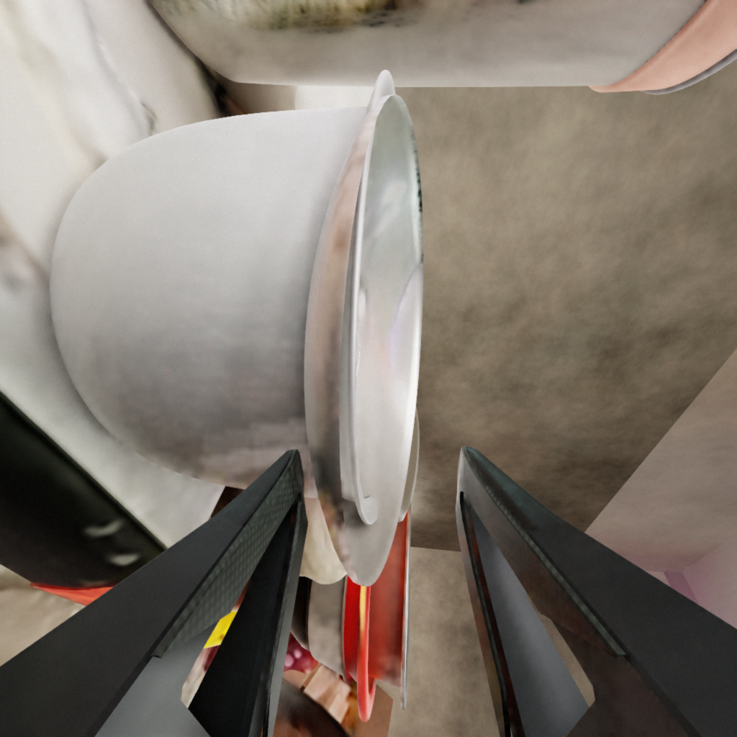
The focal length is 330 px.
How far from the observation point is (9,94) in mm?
127

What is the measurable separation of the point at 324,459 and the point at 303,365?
1.60 inches

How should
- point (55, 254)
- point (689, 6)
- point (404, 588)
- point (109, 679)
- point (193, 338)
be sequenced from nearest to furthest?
point (109, 679)
point (193, 338)
point (55, 254)
point (689, 6)
point (404, 588)

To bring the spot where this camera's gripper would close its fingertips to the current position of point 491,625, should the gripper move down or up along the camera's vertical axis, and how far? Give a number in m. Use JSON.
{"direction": "down", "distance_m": 0.029}

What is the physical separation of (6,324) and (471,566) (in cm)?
18.5

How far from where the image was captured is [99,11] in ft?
0.528

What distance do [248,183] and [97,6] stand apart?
0.153 metres

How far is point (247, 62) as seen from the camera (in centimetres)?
22.4

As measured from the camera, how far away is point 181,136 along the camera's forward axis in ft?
0.441

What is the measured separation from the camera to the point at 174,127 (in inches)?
8.32

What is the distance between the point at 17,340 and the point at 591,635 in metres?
0.196

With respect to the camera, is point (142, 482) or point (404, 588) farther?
point (404, 588)

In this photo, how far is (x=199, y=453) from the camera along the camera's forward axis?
0.462ft

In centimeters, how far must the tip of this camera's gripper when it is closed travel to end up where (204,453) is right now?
8.5

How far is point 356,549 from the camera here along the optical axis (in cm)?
14.7

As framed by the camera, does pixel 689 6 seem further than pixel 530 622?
Yes

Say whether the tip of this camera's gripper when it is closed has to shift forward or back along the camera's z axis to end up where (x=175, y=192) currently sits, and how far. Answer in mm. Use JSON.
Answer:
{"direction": "forward", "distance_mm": 21}

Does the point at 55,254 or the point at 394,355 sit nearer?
the point at 55,254

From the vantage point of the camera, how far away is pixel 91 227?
0.409ft

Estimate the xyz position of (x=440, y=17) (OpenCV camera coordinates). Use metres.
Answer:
(0.040, -0.193, 0.179)

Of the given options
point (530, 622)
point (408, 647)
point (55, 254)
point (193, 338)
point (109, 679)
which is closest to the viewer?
point (109, 679)

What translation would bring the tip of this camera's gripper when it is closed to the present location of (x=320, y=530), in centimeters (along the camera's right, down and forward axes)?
(-5.7, 15.4, 27.2)

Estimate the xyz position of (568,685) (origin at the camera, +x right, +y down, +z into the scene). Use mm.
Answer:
(40, 63, 64)

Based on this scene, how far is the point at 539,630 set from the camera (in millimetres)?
70

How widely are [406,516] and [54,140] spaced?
919 millimetres

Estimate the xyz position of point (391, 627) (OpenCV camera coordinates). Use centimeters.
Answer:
(5.2, 57.5, 72.3)

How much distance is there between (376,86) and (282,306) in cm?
8.2
